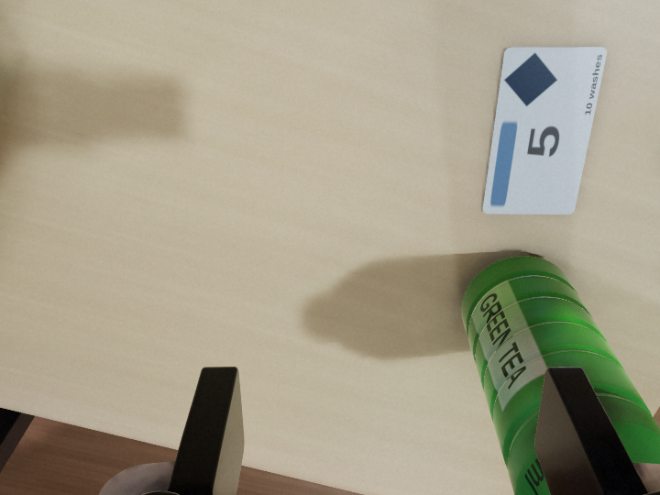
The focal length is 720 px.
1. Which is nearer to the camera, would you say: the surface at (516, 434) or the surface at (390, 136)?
the surface at (516, 434)
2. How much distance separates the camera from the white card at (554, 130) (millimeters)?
approximately 364 mm
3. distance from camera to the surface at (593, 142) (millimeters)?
approximately 369 mm
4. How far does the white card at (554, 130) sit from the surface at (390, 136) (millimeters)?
approximately 81 mm
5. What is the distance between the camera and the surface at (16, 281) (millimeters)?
approximately 407 mm
